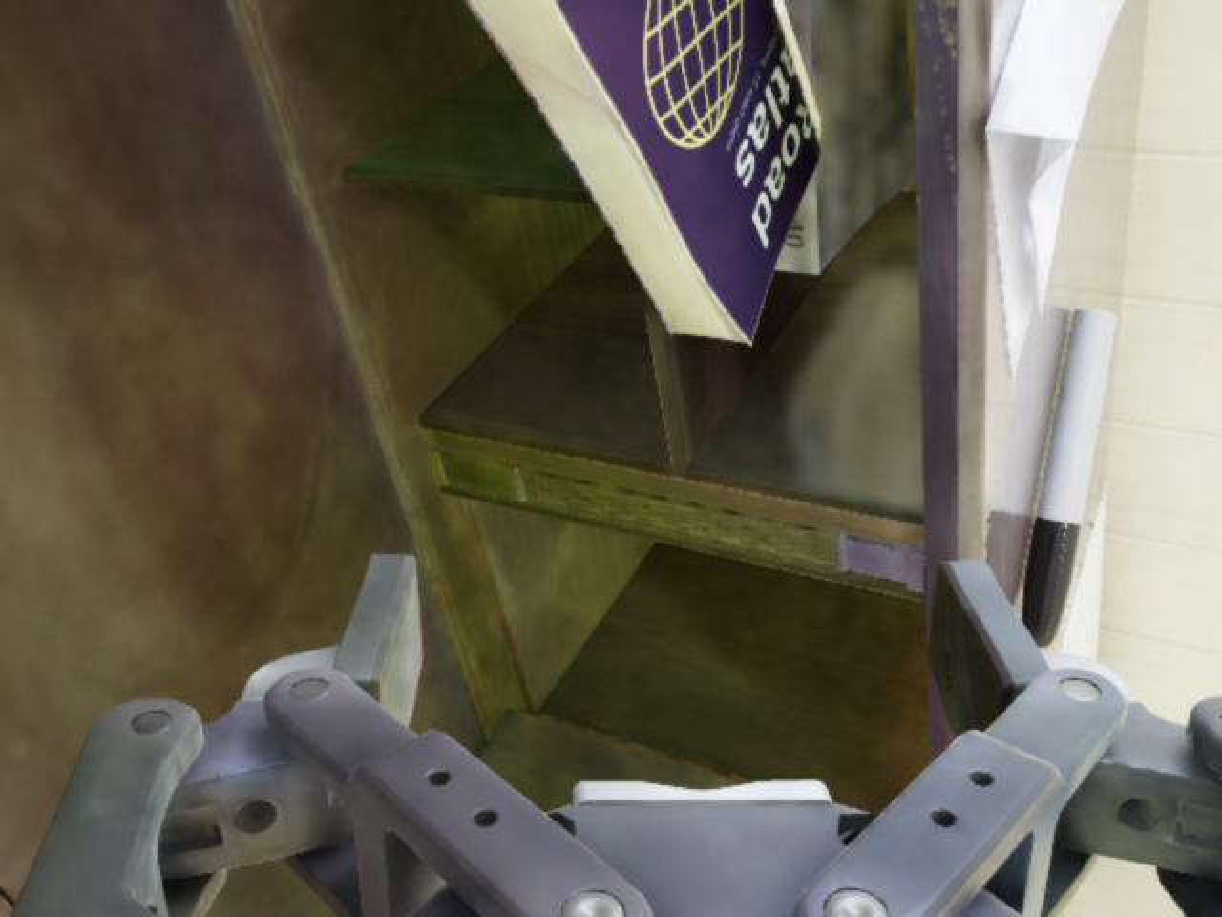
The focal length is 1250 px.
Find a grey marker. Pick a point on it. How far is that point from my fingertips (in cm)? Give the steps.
Where the fingertips would meet: pixel (672, 567), depth ≈ 22.1 cm
Grey marker: pixel (1064, 442), depth ≈ 50.4 cm
Ahead = object depth − fingertip depth = 50.4 − 22.1 = 28.3 cm
Right of the fingertips ≈ 17.2 cm
Down from the fingertips ≈ -2.6 cm
Distance = √(ahead² + right² + down²) = √(28.3² + 17.2² + (-2.6)²) = 33.2 cm
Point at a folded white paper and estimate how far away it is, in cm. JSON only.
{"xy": [1056, 71], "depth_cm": 34.3}
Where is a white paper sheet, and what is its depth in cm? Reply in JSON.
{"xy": [1079, 642], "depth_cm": 71.7}
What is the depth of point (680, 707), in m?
0.667
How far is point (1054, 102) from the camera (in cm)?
33.6
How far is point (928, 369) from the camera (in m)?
0.399
